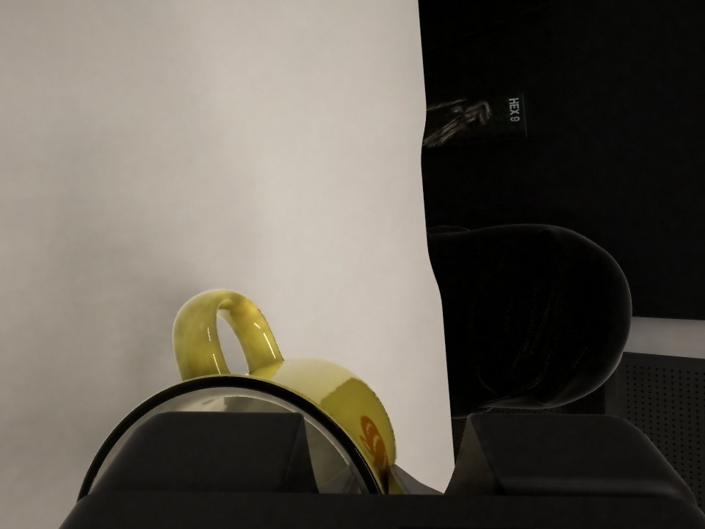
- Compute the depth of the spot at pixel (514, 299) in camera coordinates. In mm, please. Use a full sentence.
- Along the camera's viewing axis, the spot at pixel (514, 299) is 550 millimeters out.
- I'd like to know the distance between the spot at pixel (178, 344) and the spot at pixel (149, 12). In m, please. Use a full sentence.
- The straight-line distance between the spot at pixel (178, 344) and the spot at pixel (149, 12) is 0.216 meters.
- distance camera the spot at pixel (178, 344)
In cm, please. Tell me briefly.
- The spot at pixel (178, 344) sits 13.3 centimeters from the camera.
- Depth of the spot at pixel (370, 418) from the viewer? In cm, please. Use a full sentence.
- The range from the camera to the spot at pixel (370, 418) is 15.6 centimeters.
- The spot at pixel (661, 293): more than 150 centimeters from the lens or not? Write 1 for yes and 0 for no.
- 0
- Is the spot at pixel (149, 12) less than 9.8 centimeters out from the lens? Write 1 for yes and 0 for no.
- 0
